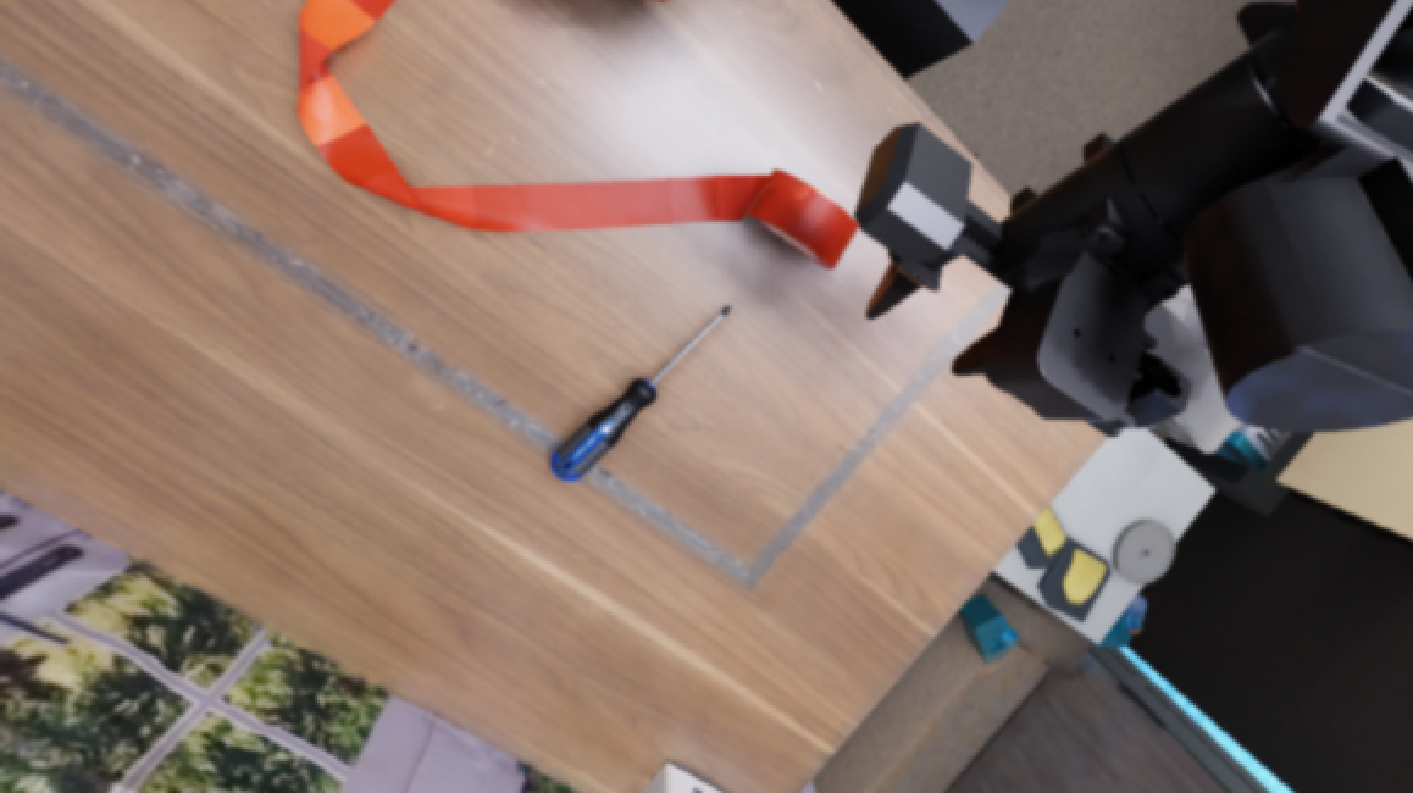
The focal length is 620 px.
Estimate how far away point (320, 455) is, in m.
0.525
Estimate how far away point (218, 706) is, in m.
0.462
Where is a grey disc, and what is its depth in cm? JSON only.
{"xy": [1150, 547], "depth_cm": 143.2}
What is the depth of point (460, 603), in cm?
57.0
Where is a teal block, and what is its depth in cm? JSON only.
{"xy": [996, 640], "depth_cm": 165.4}
